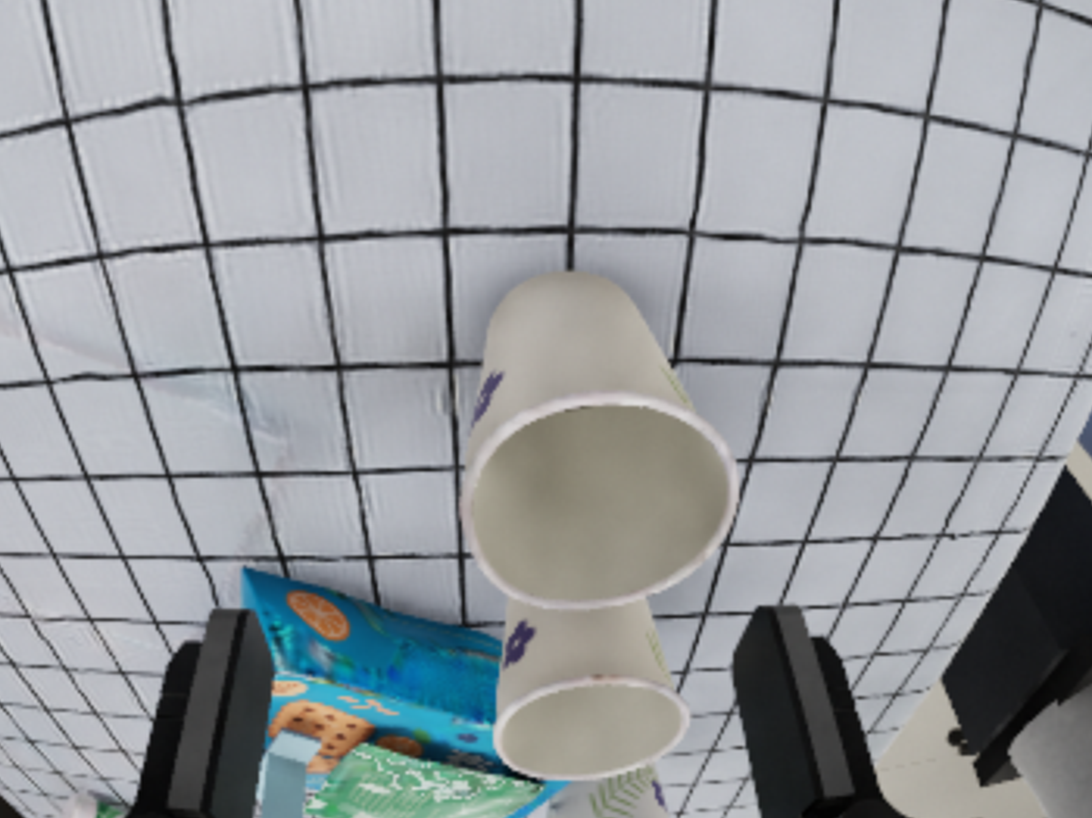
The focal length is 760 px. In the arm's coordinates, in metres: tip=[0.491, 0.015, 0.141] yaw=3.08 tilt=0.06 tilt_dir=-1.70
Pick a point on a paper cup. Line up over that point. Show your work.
Paper cup: at (547, 513)
Spot straight below the gripper: (497, 441)
Offset right in the picture: about 0.018 m
Offset up in the picture: about -0.053 m
Picture right, in the arm's axes = (cos(yaw), sin(yaw)) = (cos(3.08), sin(3.08)) = (-0.998, 0.062)
Picture up, in the arm's axes = (-sin(yaw), cos(yaw)) = (-0.062, -0.998)
Move = offset right * picture right + offset up * picture up = 0.018 * (-0.998, 0.062) + (-0.053) * (-0.062, -0.998) = (-0.015, 0.054) m
Goal = tip + move = (0.491, 0.015) + (-0.015, 0.054) = (0.476, 0.069) m
Distance to move = sqrt((-0.015)^2 + 0.054^2) = 0.056 m
Lined up already (within 0.02 m)? 0.056 >= 0.02, so no
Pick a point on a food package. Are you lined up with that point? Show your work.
Food package: at (450, 807)
Spot straight below the gripper: (497, 441)
Offset right in the picture: about -0.014 m
Offset up in the picture: about -0.243 m
Picture right, in the arm's axes = (cos(yaw), sin(yaw)) = (cos(3.08), sin(3.08)) = (-0.998, 0.062)
Picture up, in the arm's axes = (-sin(yaw), cos(yaw)) = (-0.062, -0.998)
Move = offset right * picture right + offset up * picture up = -0.014 * (-0.998, 0.062) + (-0.243) * (-0.062, -0.998) = (0.029, 0.242) m
Goal = tip + move = (0.491, 0.015) + (0.029, 0.242) = (0.520, 0.257) m
Distance to move = sqrt(0.029^2 + 0.242^2) = 0.244 m
Lined up (within 0.02 m)? 0.244 >= 0.02, so no
